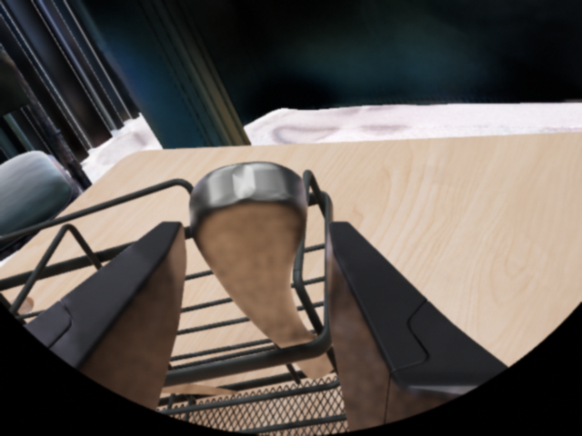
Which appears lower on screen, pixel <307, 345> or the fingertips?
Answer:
pixel <307, 345>
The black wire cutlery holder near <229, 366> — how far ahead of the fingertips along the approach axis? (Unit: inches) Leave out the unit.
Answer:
1.1
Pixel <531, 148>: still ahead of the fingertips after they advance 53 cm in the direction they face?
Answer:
no
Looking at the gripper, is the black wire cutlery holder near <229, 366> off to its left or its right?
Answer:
left
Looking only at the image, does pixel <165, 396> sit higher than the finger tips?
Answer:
no
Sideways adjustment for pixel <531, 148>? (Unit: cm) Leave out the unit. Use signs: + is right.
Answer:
+17.6
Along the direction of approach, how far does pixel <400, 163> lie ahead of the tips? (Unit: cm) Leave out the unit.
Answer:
32.3
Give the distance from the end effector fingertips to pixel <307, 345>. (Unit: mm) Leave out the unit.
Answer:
59
